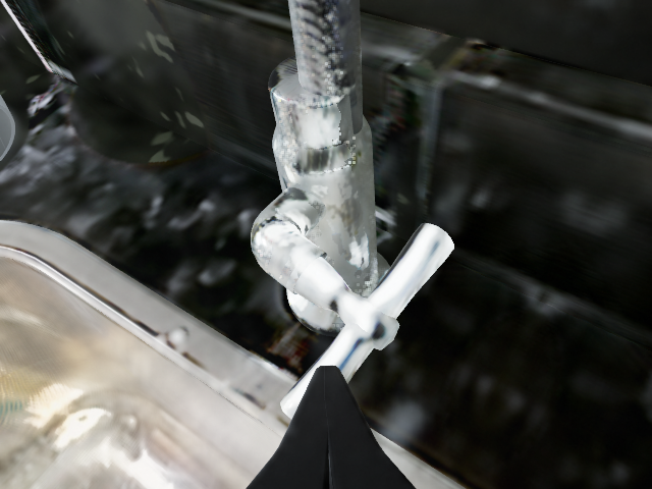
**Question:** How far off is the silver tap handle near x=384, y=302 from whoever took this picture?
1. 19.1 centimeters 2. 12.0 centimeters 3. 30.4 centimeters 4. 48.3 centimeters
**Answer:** 2

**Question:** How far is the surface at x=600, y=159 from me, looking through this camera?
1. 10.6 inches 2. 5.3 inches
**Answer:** 2

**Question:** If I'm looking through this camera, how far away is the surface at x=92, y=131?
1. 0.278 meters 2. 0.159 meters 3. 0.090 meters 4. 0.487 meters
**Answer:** 1

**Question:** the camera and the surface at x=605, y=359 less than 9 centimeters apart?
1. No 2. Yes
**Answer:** 1

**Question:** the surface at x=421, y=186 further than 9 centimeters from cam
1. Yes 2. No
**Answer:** 1

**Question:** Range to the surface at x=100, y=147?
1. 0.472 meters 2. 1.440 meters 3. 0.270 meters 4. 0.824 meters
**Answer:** 3

